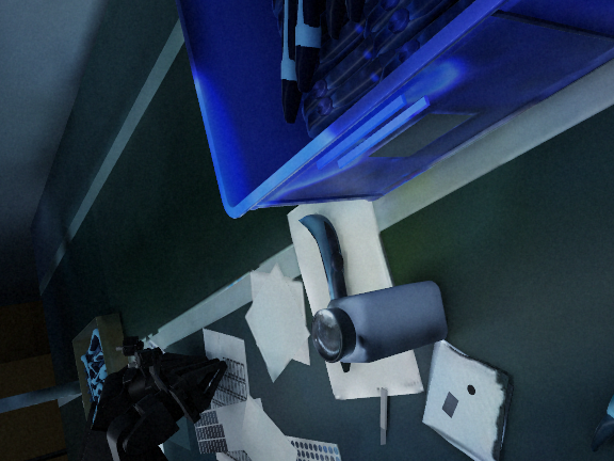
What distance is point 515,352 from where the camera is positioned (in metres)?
0.49

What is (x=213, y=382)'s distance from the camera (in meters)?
0.95

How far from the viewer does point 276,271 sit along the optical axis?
811 mm

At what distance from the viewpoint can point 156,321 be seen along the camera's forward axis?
4.259ft

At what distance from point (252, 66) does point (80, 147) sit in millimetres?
1282

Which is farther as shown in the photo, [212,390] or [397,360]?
[212,390]

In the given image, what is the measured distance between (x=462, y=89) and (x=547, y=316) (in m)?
0.21

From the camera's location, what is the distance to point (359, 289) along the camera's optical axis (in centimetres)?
65.8

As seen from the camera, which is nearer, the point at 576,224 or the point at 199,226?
the point at 576,224

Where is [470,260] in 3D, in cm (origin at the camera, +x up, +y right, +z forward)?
(-2.9, 15.4, 52.0)

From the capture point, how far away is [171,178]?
1.14 m

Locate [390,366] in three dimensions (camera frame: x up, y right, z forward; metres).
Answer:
(-0.153, 0.094, 0.626)

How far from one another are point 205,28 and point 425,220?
11.75 inches

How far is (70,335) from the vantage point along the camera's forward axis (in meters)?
2.11

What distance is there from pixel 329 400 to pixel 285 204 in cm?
32.0

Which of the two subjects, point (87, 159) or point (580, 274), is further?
point (87, 159)

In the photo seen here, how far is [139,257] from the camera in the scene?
4.450 feet
